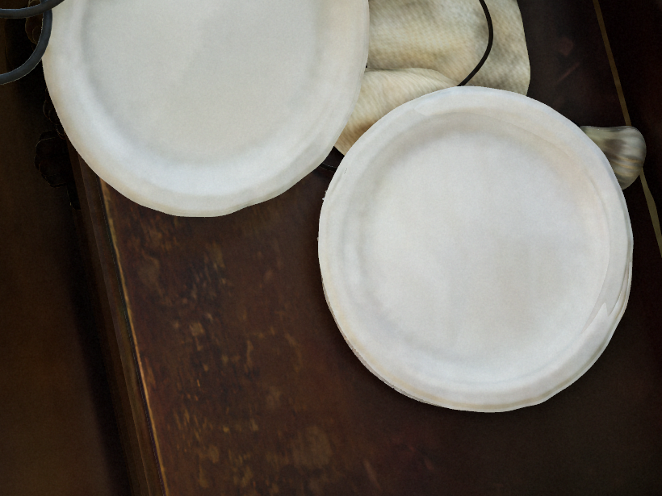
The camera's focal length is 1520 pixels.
(1) Could you estimate how far the black cord at (490, 34) is from the camera?
(a) 1.2 m
(b) 2.5 m
Solution: a
(2) What's the camera's distance to the white plate at (589, 152)?
(a) 1.2 m
(b) 1.8 m
Solution: a
(3) What's the camera depth reading for the spot at pixel (268, 302)?
(a) 1.2 m
(b) 0.6 m
(c) 1.8 m
(d) 0.8 m
Solution: a
(4) Need depth of the spot at pixel (288, 416) from the camera.
(a) 0.4 m
(b) 1.2 m
(c) 0.7 m
(d) 0.2 m
Solution: b
(5) Estimate how far from the lens the spot at pixel (393, 127) is.
(a) 4.6 m
(b) 1.2 m
(c) 2.4 m
Solution: b
